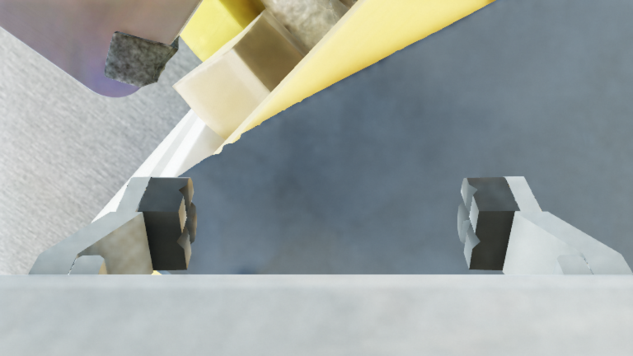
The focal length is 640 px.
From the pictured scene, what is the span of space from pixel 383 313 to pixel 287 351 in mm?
18

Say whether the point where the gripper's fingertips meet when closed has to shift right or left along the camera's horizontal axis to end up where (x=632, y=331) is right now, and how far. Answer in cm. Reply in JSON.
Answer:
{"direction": "right", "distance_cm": 4.8}

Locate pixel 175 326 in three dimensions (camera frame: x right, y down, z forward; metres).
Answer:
(-0.023, 0.024, 0.104)

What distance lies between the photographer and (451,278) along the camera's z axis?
0.378 ft

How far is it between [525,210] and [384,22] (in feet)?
0.638

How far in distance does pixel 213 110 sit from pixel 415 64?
1.289 feet

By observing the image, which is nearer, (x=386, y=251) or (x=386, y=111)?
(x=386, y=111)

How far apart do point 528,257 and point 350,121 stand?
0.655 feet

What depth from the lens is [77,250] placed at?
0.436ft

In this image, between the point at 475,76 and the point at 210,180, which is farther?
the point at 210,180

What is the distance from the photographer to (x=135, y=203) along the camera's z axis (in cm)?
14.9

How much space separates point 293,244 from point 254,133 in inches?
2.56

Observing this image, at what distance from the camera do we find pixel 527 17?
1.009ft

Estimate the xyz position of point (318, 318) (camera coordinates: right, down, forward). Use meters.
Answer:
(0.000, 0.023, 0.106)

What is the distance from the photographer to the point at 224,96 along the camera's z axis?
67.2 centimetres

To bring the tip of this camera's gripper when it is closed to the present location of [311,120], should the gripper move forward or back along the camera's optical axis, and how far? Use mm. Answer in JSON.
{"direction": "forward", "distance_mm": 174}

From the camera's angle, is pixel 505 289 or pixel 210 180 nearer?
pixel 505 289

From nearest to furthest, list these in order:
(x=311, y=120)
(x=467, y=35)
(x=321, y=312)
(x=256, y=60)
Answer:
(x=321, y=312)
(x=467, y=35)
(x=311, y=120)
(x=256, y=60)

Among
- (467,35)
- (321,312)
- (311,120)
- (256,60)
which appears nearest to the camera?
(321,312)

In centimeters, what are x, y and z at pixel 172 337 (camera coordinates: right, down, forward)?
(-2.3, 2.5, 10.3)

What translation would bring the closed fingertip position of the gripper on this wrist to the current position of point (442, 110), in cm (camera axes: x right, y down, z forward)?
(6.1, -3.9, 16.1)

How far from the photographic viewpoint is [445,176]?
0.339m

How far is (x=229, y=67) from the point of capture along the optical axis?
2.156 ft

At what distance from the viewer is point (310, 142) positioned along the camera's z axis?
0.345 metres

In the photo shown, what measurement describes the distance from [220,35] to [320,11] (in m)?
0.116

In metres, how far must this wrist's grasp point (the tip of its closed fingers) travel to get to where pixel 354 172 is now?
0.180

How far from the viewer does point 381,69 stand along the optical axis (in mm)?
325
